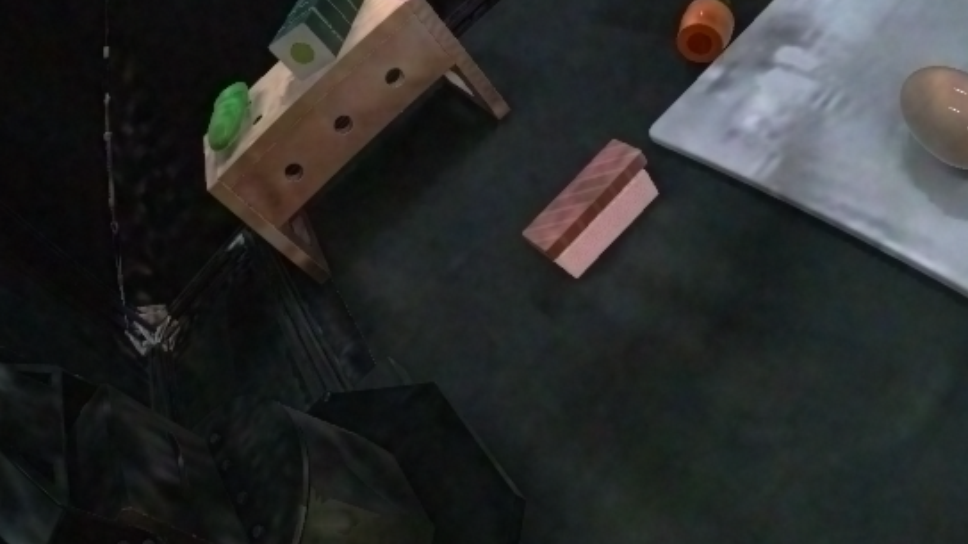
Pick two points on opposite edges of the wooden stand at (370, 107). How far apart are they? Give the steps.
Actual span: about 20.3 cm
Edges: (246, 223), (450, 34)
Span in pixels = sqrt((450 - 246)^2 + (223 - 34)^2) = 278 px
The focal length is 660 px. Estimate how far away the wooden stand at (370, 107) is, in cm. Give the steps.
Distance from the camera = focal length * actual span / span in pixels = 660 * 20.3 / 278 = 48.2 cm
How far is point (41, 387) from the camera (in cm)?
21.2
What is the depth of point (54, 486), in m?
0.167
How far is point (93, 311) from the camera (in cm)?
60.3
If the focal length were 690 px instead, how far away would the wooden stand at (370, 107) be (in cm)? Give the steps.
Distance from the camera = focal length * actual span / span in pixels = 690 * 20.3 / 278 = 50.4 cm
